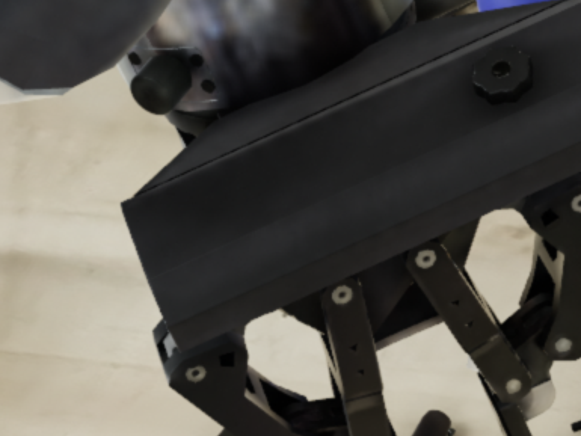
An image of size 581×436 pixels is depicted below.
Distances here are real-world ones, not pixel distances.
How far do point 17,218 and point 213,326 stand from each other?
503 mm

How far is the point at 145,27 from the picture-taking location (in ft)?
2.320

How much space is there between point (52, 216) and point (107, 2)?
0.558m

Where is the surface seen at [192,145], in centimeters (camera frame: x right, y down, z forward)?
(-2.5, -1.9, 78.2)

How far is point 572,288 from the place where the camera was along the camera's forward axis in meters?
0.874

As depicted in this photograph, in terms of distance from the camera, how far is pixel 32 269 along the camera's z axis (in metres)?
1.212

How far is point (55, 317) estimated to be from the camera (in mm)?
1180

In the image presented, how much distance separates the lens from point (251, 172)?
75.6 cm

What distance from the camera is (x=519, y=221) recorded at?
3.707 feet

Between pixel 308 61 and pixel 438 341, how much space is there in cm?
31.9

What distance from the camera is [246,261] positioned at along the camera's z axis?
0.745 m

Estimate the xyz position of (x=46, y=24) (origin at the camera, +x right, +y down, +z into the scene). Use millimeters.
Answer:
(-55, -43, 680)

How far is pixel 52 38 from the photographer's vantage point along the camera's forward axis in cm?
68.2

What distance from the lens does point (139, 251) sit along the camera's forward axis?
2.464ft

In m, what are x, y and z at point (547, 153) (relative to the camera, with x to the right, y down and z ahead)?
(0.063, -0.016, 0.746)
